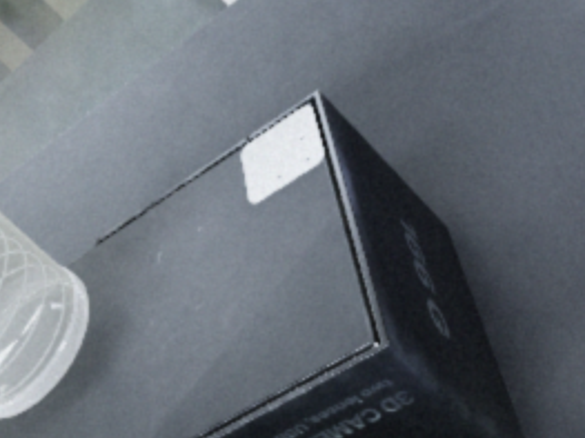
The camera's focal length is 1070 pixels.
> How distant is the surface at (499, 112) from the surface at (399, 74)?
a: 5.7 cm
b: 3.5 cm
a
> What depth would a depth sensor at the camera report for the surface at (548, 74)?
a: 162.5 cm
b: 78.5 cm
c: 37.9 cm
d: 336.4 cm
c
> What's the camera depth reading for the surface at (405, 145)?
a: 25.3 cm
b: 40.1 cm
b
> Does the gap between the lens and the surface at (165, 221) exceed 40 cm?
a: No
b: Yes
a
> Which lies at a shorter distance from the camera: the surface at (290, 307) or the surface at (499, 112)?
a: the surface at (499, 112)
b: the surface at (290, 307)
b
